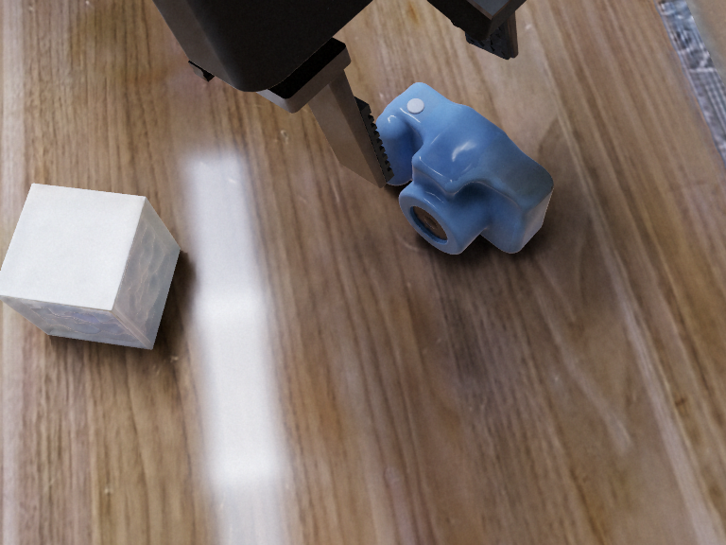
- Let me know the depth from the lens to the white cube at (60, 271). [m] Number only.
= 0.328
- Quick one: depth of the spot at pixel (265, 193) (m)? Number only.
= 0.395
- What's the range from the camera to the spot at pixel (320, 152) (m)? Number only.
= 0.402
